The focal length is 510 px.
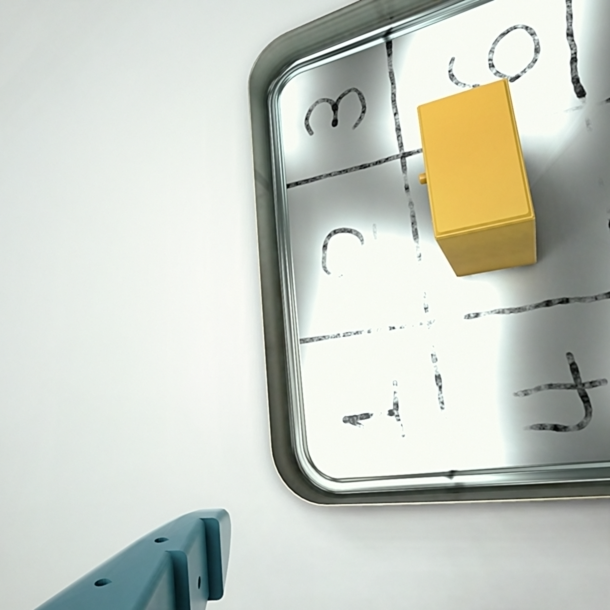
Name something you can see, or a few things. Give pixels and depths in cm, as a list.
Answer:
- yellow block (470, 137): 13.2 cm

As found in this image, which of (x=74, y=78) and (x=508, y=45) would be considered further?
(x=74, y=78)

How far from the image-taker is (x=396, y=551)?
158 millimetres

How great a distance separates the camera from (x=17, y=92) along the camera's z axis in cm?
29.5

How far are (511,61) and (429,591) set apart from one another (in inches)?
6.79

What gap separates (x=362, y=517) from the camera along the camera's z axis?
0.540 feet

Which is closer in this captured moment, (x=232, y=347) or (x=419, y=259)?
(x=419, y=259)

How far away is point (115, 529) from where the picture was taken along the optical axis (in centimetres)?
20.3

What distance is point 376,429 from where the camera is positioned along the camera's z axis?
0.17 m

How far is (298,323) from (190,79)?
0.440 ft

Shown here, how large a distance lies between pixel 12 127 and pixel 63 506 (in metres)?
0.21

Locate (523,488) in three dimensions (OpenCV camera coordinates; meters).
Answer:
(0.061, 0.052, 0.144)

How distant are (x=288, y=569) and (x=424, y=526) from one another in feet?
0.16

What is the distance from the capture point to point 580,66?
0.16 m

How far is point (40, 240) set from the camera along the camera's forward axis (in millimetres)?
259

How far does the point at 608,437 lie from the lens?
140mm

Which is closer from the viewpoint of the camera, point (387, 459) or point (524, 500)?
point (524, 500)

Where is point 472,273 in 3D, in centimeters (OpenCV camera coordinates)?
(5.3, -1.0, 16.2)
